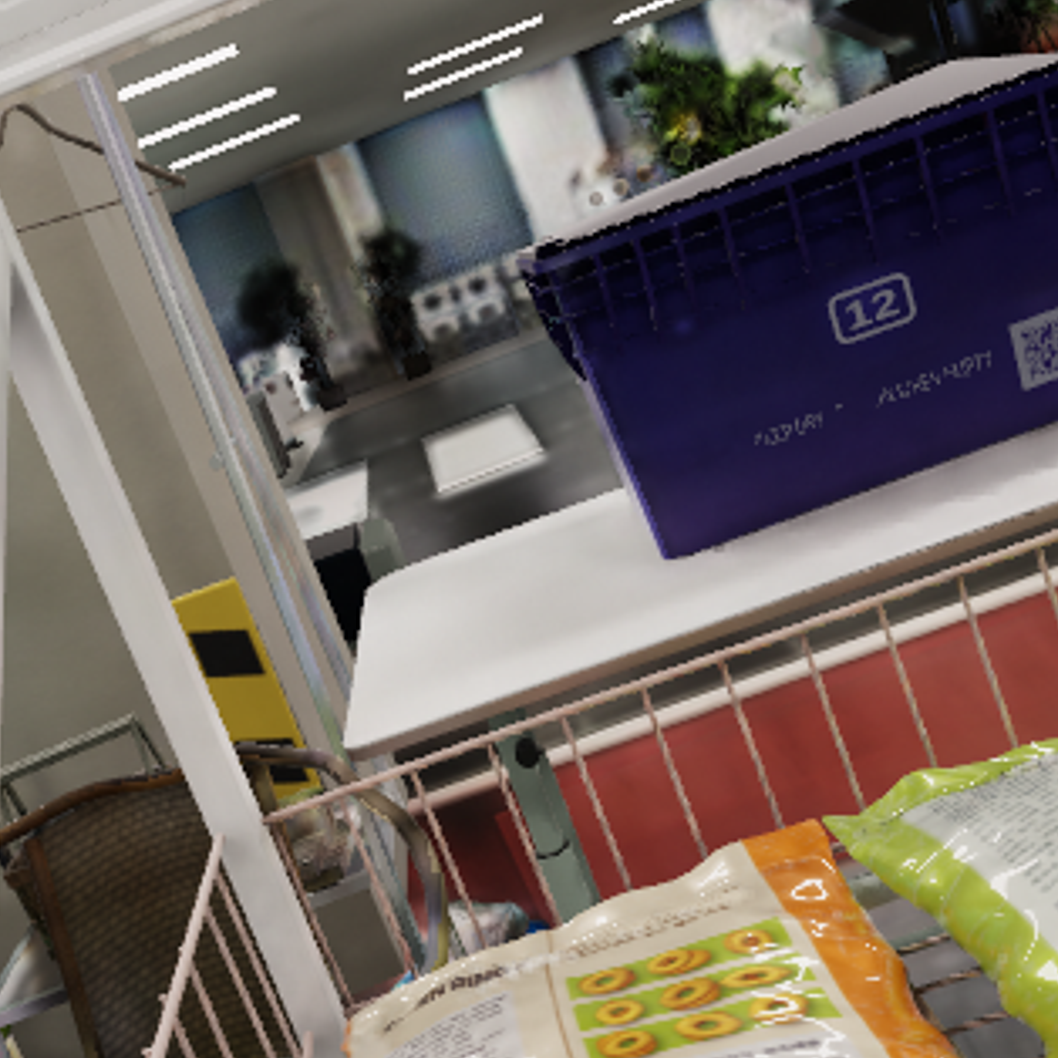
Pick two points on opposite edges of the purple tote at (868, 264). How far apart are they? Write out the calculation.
True span: about 36.7 cm
Opposite edges: (815, 118), (942, 464)
Span in pixels = sqrt((942 - 815)^2 + (464 - 118)^2) = 369 px
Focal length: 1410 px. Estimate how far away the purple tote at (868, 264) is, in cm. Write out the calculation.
Depth = focal length * true span / span in pixels = 1410 * 36.7 / 369 = 140.2 cm
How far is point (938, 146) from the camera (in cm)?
123.9
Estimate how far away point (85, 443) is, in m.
0.437
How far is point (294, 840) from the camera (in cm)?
175.1
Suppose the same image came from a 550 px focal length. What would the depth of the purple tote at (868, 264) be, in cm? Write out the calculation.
Depth = focal length * true span / span in pixels = 550 * 36.7 / 369 = 54.7 cm
